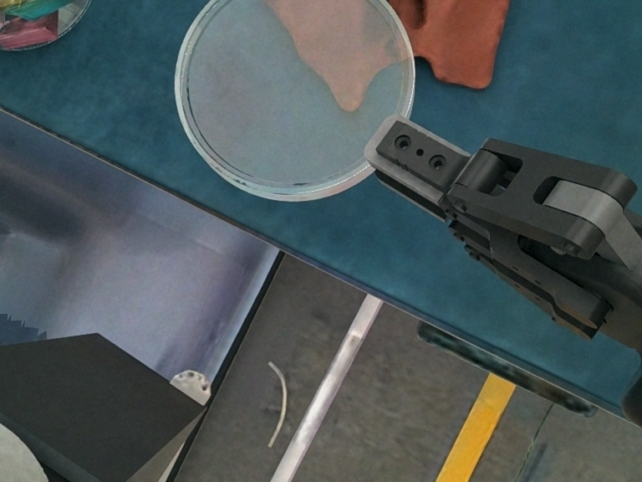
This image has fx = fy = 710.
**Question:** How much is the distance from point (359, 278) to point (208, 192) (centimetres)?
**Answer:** approx 10.4 cm

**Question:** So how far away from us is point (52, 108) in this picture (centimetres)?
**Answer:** Somewhere near 42.9 cm.

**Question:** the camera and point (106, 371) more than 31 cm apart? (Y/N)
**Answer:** Y.

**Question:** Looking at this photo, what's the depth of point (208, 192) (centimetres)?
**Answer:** 42.4 cm.

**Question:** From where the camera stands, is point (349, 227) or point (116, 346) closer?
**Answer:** Going with point (349, 227).

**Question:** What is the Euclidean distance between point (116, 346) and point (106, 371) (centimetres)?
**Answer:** roughly 11.3 cm

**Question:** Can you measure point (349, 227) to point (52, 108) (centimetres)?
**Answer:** Roughly 19.3 cm.

